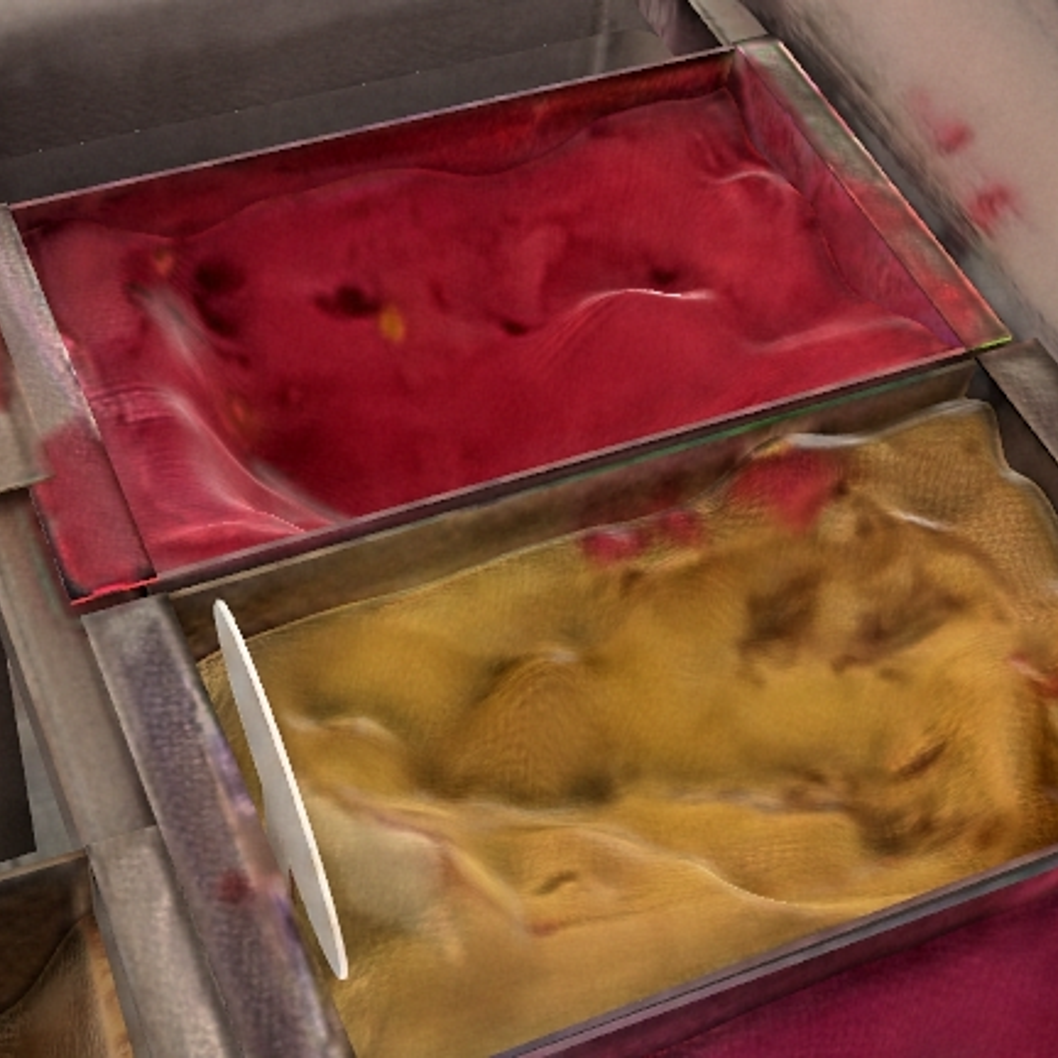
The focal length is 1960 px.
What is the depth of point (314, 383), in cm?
51.6
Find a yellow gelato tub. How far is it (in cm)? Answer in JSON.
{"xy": [672, 615], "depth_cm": 43.6}
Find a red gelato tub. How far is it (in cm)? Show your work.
Location: (620, 233)
Opposite edges: (32, 411), (895, 188)
Size in the image = sqrt((895 - 32)^2 + (411 - 188)^2) = 891 px
Physical size ≈ 22.1 cm
Depth = focal length * physical size / size in the image = 1960 * 22.1 / 891 = 48.6 cm
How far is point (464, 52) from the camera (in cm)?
58.6
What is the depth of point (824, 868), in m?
0.42
